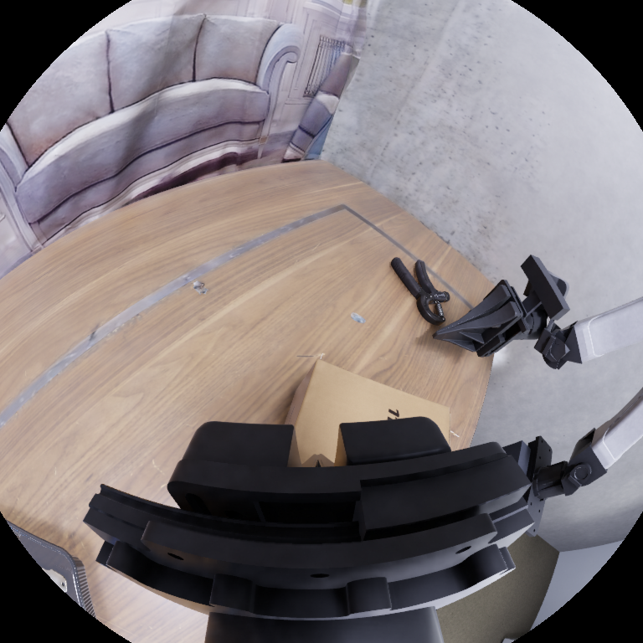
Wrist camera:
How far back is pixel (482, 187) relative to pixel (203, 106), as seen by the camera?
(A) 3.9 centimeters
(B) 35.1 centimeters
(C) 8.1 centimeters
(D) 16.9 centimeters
(D) 16.9 centimeters
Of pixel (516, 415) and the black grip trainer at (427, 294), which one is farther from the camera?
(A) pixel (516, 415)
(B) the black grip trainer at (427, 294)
(A) pixel (516, 415)
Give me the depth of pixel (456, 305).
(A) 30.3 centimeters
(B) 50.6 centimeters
(B) 50.6 centimeters
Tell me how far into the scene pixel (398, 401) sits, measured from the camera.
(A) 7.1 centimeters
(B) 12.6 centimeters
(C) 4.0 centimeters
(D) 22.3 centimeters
(D) 22.3 centimeters
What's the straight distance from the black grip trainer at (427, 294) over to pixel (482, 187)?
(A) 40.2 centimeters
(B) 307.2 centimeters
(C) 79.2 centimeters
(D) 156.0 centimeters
(A) 40.2 centimeters
